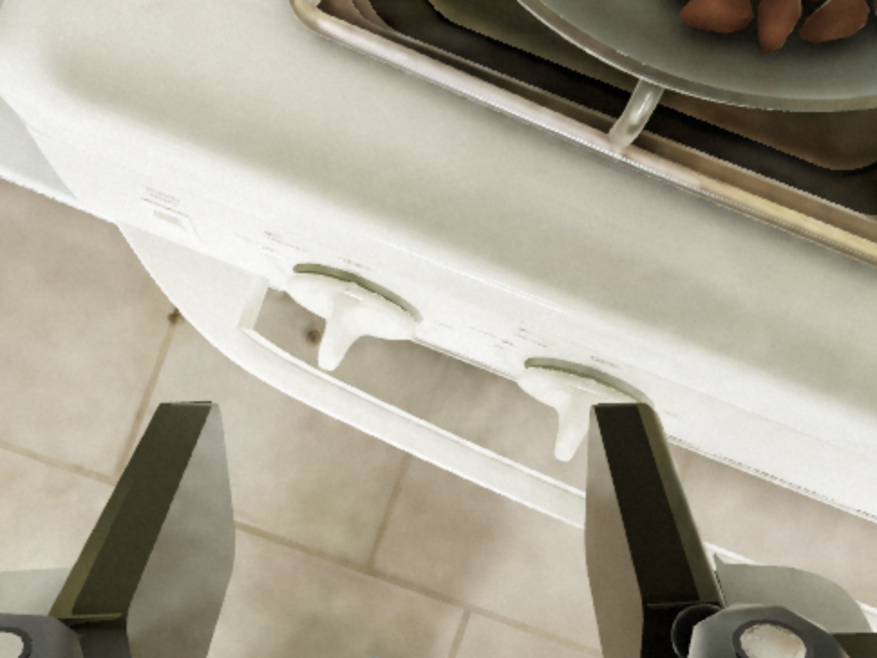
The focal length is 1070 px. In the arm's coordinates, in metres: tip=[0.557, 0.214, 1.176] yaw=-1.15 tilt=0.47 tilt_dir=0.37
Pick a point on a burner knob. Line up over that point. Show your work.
Burner knob: pixel (369, 308)
Where the gripper would land: (431, 369)
Error right in the image ≈ -0.019 m
Error up in the image ≈ 0.031 m
Image right, in the arm's axes = (cos(yaw), sin(yaw)) = (cos(-1.15), sin(-1.15)) = (0.408, -0.913)
Image up, in the arm's axes = (-sin(yaw), cos(yaw)) = (0.913, 0.408)
Move = error right * image right + error up * image up = -0.019 * (0.408, -0.913) + 0.031 * (0.913, 0.408) = (0.021, 0.030) m
Target = tip + move = (0.557, 0.214) + (0.021, 0.030) = (0.578, 0.244) m
Length of the move = sqrt(0.021^2 + 0.030^2) = 0.037 m
Lined up before moving (within 0.02 m)? 0.037 >= 0.02, so no
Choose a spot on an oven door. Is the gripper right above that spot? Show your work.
Oven door: pixel (219, 300)
Where the gripper would land: (431, 369)
Error right in the image ≈ -0.087 m
Error up in the image ≈ 0.037 m
Image right, in the arm's axes = (cos(yaw), sin(yaw)) = (cos(-1.15), sin(-1.15)) = (0.408, -0.913)
Image up, in the arm's axes = (-sin(yaw), cos(yaw)) = (0.913, 0.408)
Move = error right * image right + error up * image up = -0.087 * (0.408, -0.913) + 0.037 * (0.913, 0.408) = (-0.002, 0.095) m
Target = tip + move = (0.557, 0.214) + (-0.002, 0.095) = (0.555, 0.309) m
Length of the move = sqrt((-0.002)^2 + 0.095^2) = 0.095 m
Lined up (within 0.02 m)? 0.095 >= 0.02, so no
